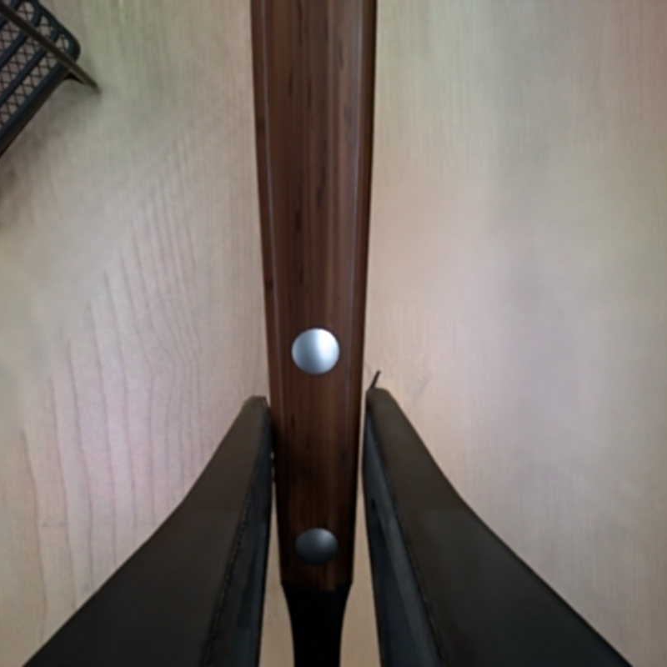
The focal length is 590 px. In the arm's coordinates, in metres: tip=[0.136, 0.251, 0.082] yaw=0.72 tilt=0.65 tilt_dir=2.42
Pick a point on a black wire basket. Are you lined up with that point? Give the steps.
Black wire basket: at (3, 140)
Going straight down, the gripper lands at: (345, 364)
Gap right in the image ≈ -0.105 m
Gap up in the image ≈ 0.071 m
Image right, in the arm's axes = (cos(yaw), sin(yaw)) = (cos(0.72), sin(0.72)) = (0.752, 0.659)
Image up, in the arm's axes = (-sin(yaw), cos(yaw)) = (-0.659, 0.752)
Move = gap right × image right + gap up × image up = -0.105 × (0.752, 0.659) + 0.071 × (-0.659, 0.752) = (-0.126, -0.016) m
Goal = tip + move = (0.136, 0.251) + (-0.126, -0.016) = (0.010, 0.235) m
Distance to move = √((-0.126)² + (-0.016)²) = 0.127 m
Lined up (within 0.02 m)? 0.127 ≥ 0.02, so no
